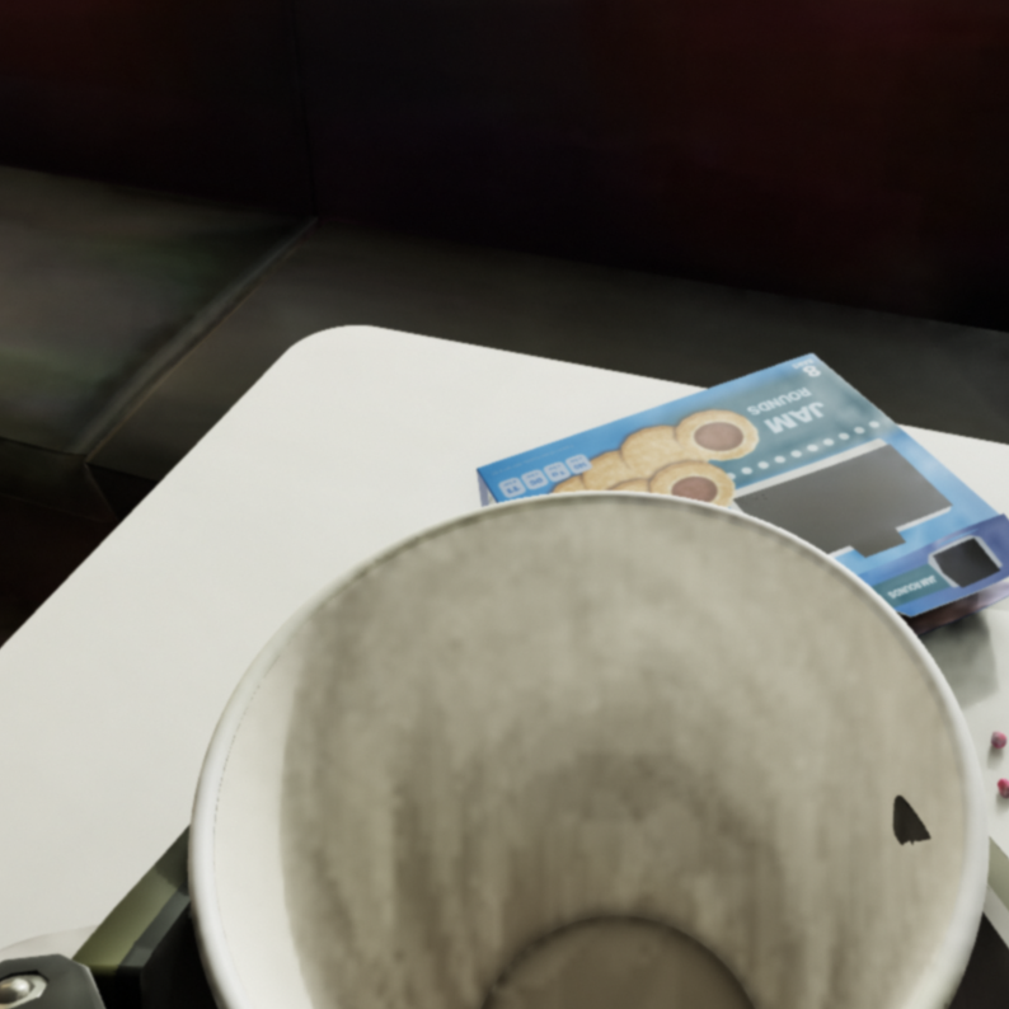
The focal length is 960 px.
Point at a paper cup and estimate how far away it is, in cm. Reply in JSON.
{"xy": [572, 697], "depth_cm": 16.4}
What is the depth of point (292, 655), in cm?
12.4
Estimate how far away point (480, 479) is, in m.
0.457
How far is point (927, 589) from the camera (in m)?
0.400
